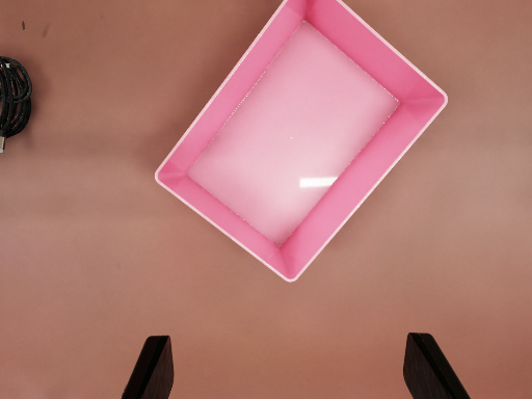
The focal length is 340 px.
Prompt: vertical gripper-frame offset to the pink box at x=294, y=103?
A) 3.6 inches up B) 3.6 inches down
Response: A

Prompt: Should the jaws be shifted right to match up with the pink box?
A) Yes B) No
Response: A

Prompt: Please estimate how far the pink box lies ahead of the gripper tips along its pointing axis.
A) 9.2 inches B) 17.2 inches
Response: B

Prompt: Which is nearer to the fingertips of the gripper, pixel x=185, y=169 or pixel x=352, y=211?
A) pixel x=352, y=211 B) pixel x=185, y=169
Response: A

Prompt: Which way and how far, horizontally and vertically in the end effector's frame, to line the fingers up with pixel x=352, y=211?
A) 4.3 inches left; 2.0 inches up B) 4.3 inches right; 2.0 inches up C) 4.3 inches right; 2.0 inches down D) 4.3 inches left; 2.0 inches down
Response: C

